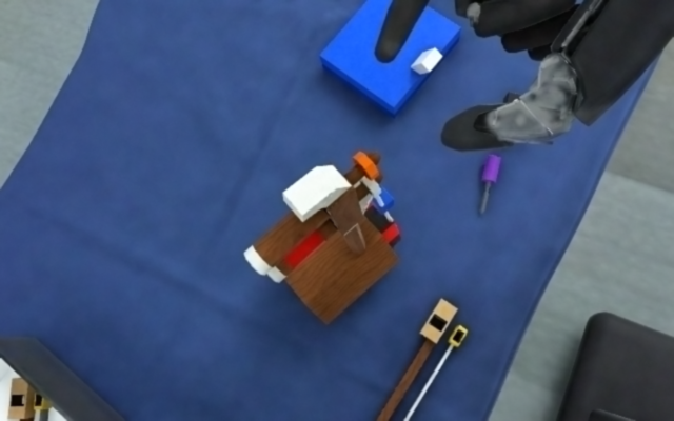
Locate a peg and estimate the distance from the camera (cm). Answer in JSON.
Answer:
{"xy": [275, 240], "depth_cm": 30.3}

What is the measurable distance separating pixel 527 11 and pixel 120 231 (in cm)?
48.2

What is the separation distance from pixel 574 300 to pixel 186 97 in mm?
950

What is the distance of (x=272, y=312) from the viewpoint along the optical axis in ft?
1.816

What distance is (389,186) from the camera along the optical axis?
0.570 m

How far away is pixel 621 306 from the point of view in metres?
1.185

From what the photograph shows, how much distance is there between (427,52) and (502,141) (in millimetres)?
343

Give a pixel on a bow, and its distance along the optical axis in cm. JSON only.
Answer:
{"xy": [442, 305], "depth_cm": 51.9}

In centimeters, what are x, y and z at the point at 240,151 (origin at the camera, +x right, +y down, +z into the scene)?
(-10.4, -6.4, 59.9)

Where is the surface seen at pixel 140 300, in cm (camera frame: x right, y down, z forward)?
(-20.3, 9.3, 57.2)

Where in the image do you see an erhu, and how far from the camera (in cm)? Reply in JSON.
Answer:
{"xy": [356, 267], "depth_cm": 47.4}

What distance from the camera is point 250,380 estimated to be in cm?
54.0

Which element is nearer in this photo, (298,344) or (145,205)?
(298,344)

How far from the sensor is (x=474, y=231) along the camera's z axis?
549mm

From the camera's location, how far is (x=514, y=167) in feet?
1.837

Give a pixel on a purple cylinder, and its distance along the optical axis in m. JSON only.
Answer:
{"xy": [493, 163], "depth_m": 0.547}

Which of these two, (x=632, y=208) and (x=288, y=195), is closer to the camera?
(x=288, y=195)

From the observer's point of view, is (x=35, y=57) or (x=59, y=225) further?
(x=35, y=57)

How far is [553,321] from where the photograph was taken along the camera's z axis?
1.194 m

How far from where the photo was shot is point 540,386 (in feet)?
3.824

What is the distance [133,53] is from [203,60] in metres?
0.088
